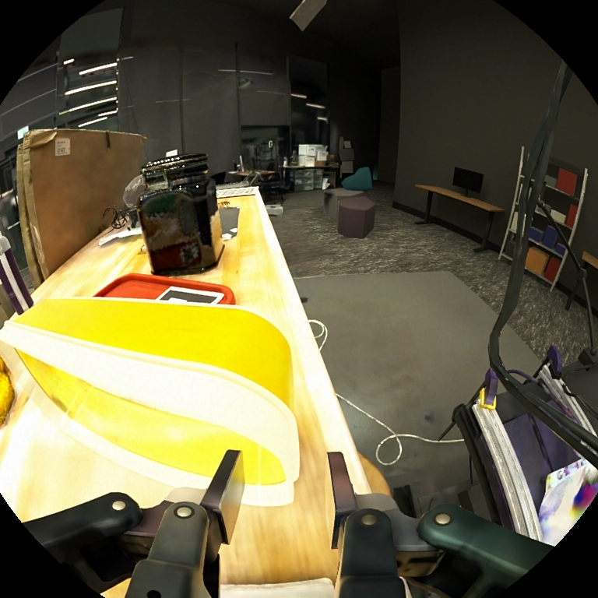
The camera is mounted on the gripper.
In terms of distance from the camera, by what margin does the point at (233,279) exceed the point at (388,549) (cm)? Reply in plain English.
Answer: 30.5 centimeters farther.
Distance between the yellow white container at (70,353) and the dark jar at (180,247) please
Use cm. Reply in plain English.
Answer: It comes to 28.3 centimeters.
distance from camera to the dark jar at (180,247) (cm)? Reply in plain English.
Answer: It's about 32.3 centimeters away.
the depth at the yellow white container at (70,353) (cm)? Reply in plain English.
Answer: Close to 6.9 centimeters.
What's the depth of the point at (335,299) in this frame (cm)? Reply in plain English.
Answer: Estimated at 204.9 centimeters.
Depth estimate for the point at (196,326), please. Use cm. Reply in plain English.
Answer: About 9.3 centimeters from the camera.
